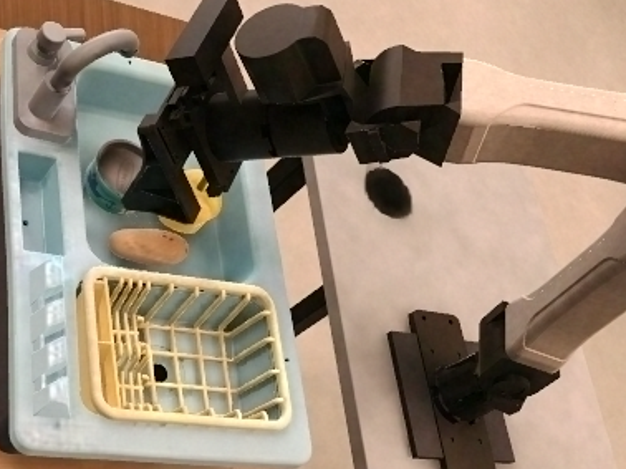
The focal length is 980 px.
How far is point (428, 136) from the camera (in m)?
0.71
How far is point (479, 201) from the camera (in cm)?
126.2
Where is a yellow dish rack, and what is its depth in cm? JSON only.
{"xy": [95, 367], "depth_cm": 75.1}
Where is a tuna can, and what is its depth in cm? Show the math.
Position in the image: (100, 194)
Opposite edges: (86, 169), (120, 215)
Size in pixels = √((120 - 86)² + (215 - 169)²) = 57 px
True size ≈ 5.3 cm
Distance = focal length × true size / size in pixels = 980 × 5.3 / 57 = 91.1 cm
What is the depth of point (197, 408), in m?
0.85
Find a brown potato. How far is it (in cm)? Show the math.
Position in the image: (125, 241)
Opposite edges: (109, 247), (188, 247)
Size in pixels = 188 - 109 = 79 px
True size ≈ 7.4 cm
Distance = focal length × true size / size in pixels = 980 × 7.4 / 79 = 91.8 cm
